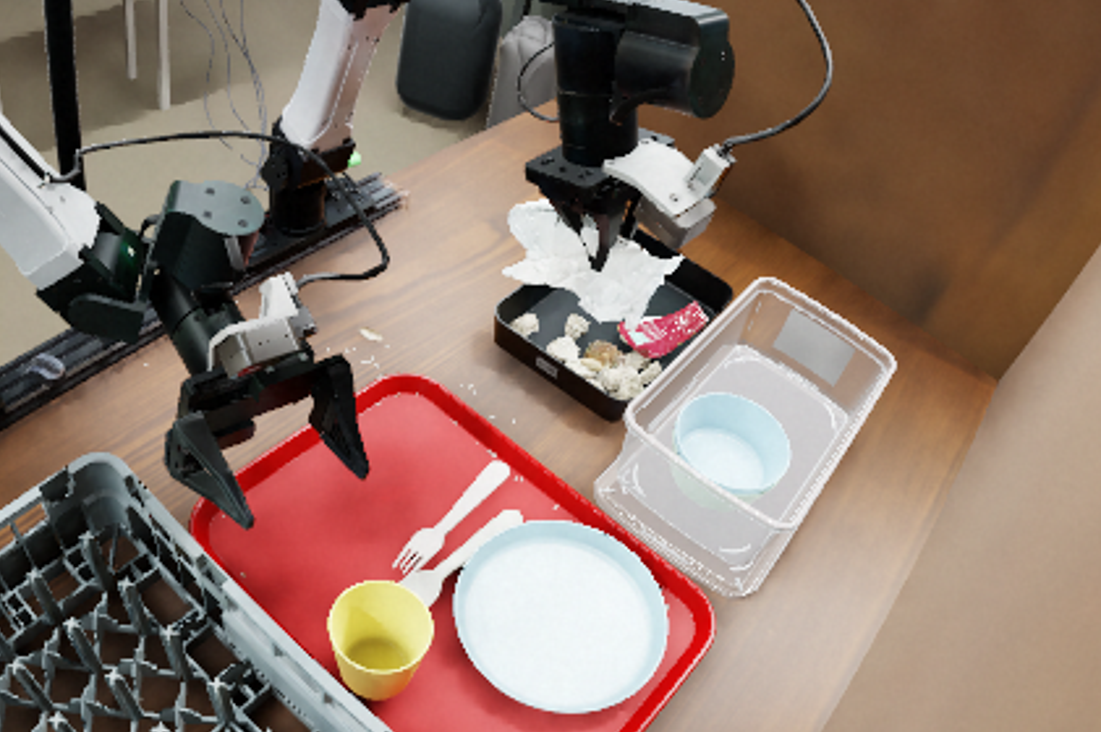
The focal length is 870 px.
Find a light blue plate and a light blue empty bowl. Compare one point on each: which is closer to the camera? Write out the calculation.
Light blue plate: at (592, 628), depth ~ 72.2 cm
Light blue empty bowl: at (733, 424), depth ~ 88.9 cm
Comparison: 72.2 < 88.9
Answer: light blue plate
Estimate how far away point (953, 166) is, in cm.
102.0
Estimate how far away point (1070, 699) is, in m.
0.310
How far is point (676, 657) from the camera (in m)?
0.719
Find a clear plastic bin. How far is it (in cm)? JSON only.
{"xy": [814, 388], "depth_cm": 99.5}
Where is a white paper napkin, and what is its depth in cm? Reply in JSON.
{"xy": [553, 249], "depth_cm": 68.6}
